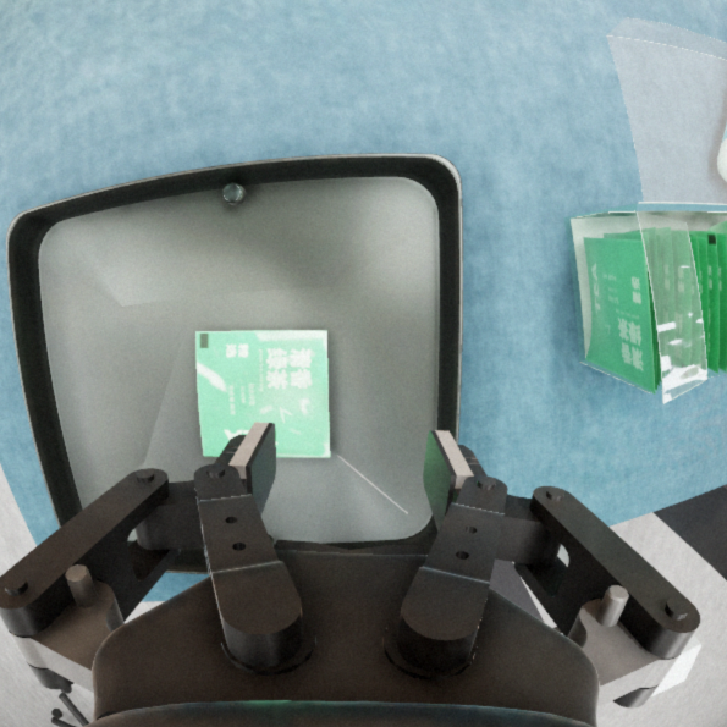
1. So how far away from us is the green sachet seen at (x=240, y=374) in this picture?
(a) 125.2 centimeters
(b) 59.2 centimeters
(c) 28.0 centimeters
(c) 28.0 centimeters
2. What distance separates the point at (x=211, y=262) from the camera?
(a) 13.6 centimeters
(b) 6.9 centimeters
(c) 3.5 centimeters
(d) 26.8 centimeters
(d) 26.8 centimeters
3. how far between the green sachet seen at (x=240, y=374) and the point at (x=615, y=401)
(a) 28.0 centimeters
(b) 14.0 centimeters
(a) 28.0 centimeters
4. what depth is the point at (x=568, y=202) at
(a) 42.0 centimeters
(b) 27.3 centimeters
(b) 27.3 centimeters
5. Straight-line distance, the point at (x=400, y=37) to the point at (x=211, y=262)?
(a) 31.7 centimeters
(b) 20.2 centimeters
(b) 20.2 centimeters
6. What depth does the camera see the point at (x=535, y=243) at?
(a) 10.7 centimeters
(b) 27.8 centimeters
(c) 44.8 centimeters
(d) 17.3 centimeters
(b) 27.8 centimeters
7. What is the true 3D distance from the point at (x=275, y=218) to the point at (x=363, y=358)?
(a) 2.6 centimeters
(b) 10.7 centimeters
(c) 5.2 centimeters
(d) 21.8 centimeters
(b) 10.7 centimeters
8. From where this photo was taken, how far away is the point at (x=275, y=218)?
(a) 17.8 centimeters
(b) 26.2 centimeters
(b) 26.2 centimeters
